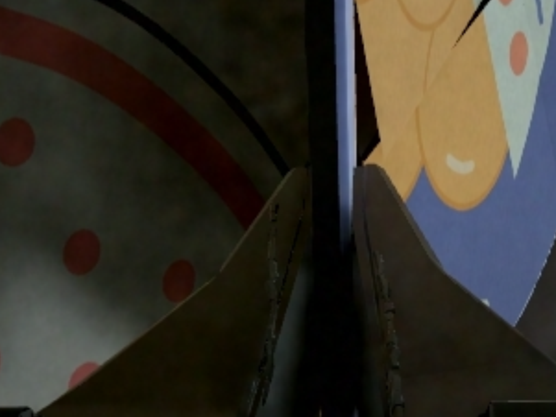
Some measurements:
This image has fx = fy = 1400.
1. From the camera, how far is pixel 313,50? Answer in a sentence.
Pixel 313,50 lies at roughly 0.113m from the camera.
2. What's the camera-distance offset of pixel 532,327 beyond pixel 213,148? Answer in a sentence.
In this image, pixel 532,327 is behind pixel 213,148 by roughly 0.071m.
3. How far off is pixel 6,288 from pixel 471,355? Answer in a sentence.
Pixel 6,288 lies at a distance from pixel 471,355 of about 0.084m.
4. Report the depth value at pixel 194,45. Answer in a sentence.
From the lens, pixel 194,45 is about 0.179m away.
